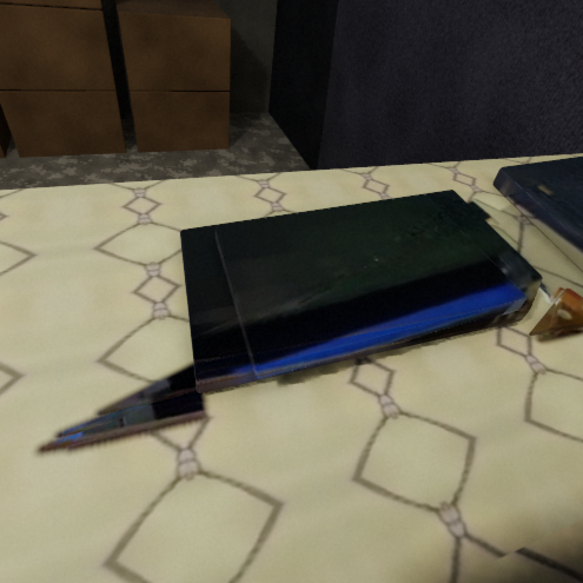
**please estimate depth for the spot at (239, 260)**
About 25.5 cm.

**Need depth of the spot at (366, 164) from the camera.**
About 115.6 cm.

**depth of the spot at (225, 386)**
About 21.8 cm.

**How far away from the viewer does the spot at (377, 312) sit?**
About 23.7 cm.

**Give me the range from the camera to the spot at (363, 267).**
About 26.5 cm.

